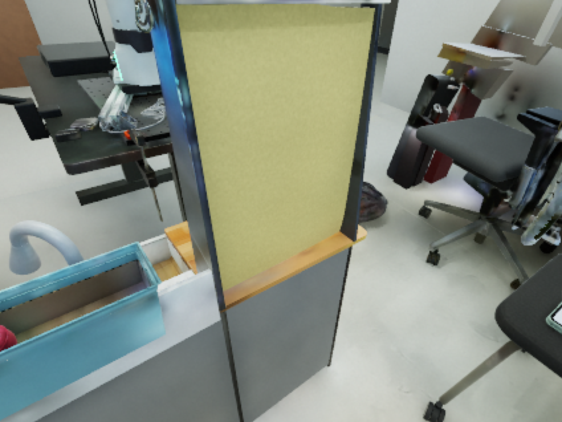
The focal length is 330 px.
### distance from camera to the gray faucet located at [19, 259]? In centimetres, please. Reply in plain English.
Its depth is about 48.3 centimetres.

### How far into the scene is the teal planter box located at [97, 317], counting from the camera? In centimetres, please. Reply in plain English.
40.4 centimetres.

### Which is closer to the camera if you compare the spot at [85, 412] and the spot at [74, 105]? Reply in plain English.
The spot at [85, 412] sits closer.

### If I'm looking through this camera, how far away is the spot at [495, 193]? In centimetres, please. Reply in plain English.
Close to 132.9 centimetres.

